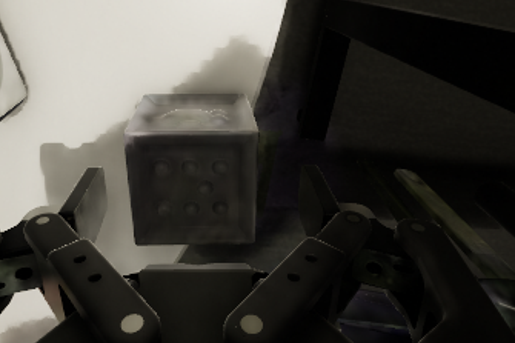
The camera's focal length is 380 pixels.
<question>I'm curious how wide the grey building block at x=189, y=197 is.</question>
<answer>That'd be about 0.054 m.</answer>
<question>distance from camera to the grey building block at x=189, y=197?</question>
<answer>Roughly 0.164 m.</answer>
